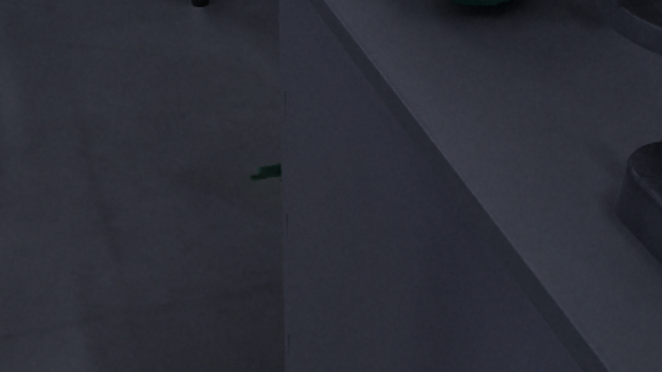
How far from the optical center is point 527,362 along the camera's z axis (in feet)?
1.269

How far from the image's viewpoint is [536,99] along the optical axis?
1.453 ft

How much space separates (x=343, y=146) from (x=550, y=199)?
0.184m

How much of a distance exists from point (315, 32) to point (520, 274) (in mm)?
243

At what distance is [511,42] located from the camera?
483mm

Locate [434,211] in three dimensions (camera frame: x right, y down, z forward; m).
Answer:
(0.042, 0.011, 0.447)

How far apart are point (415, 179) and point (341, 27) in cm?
8.7

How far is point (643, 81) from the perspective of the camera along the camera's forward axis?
1.492 feet

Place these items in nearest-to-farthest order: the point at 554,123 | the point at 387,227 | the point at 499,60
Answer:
the point at 554,123, the point at 499,60, the point at 387,227

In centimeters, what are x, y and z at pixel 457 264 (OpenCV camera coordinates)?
(5.0, 3.1, 43.4)

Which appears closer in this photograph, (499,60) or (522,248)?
(522,248)

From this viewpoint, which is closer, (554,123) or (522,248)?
(522,248)

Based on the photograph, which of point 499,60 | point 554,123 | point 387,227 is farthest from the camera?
point 387,227

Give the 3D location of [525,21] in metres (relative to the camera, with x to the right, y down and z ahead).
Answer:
(0.088, -0.075, 0.499)

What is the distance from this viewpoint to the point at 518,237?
0.368m

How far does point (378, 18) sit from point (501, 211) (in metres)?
0.155

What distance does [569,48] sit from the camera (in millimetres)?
478

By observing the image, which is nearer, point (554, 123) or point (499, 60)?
point (554, 123)

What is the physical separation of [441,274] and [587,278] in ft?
0.352

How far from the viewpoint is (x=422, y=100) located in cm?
44.2

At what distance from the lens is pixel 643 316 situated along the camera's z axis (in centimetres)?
33.7

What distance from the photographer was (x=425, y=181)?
0.451 meters
